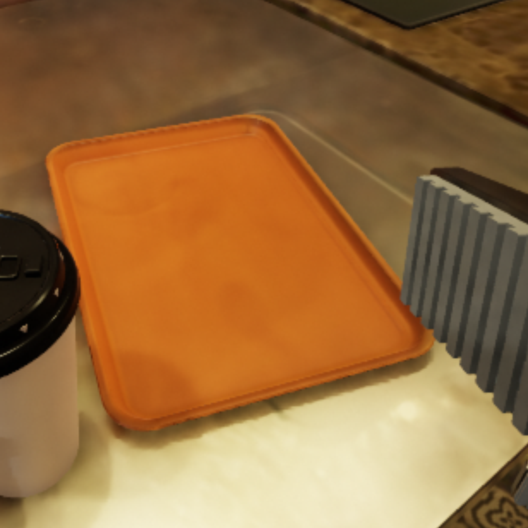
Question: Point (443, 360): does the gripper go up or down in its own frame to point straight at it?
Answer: Shift down.

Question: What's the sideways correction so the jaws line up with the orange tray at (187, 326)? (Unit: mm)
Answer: Maybe 20 mm to the right.

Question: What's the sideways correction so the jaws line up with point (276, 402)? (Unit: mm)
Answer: Maybe 72 mm to the right.

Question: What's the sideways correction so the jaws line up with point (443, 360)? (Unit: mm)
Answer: Maybe 187 mm to the right.

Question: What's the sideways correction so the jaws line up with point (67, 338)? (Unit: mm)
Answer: Maybe 39 mm to the left.

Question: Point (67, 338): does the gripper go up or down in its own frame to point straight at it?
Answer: Go down.

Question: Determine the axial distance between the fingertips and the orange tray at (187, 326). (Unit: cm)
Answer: Approx. 24.9 cm.

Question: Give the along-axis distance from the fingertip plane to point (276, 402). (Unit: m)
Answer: Approx. 0.194 m.

